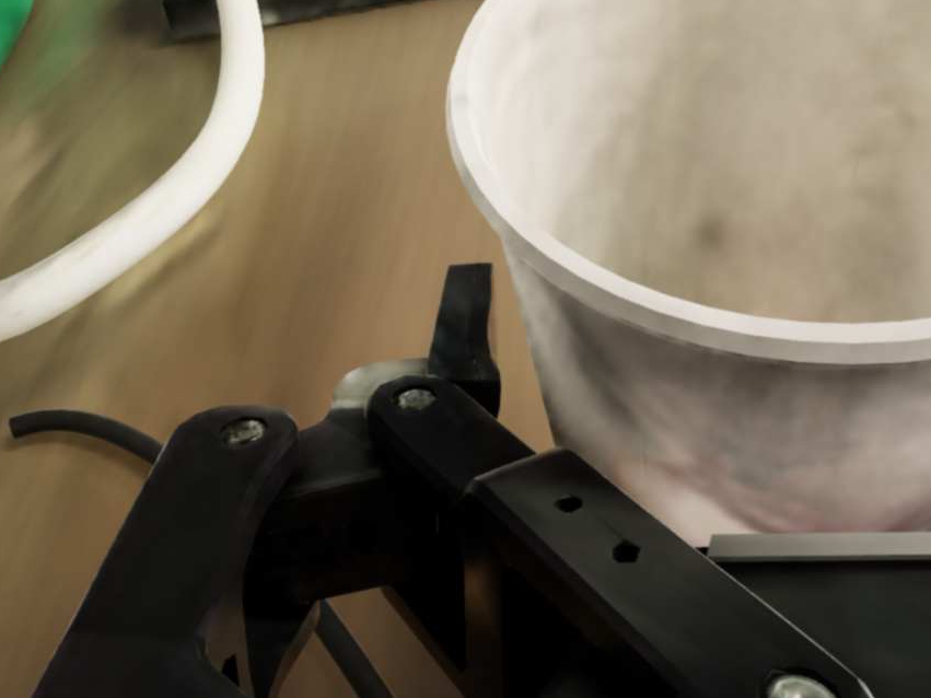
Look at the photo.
> how far to the point at 44,543 from the fingertips
Tell me briefly.
About 14.7 centimetres.
> What's the left/right, up/down, in/out move that gets the jaws onto the point at 696,197? Reply in plain English.
0.3 centimetres left, 1.2 centimetres up and 1.3 centimetres forward, relative to the hand.
